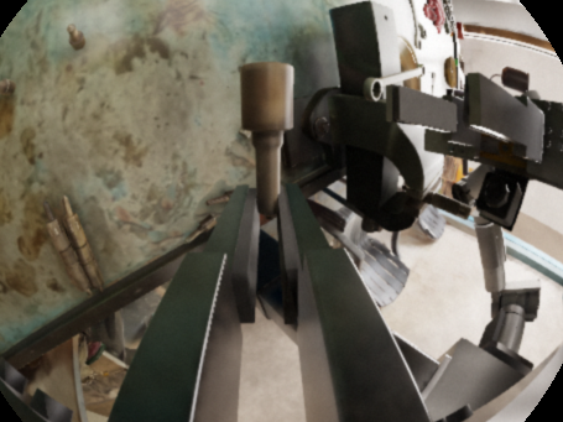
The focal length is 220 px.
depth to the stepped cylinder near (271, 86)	5 cm.
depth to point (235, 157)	25 cm.
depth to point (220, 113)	22 cm.
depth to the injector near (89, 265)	16 cm.
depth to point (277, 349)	131 cm.
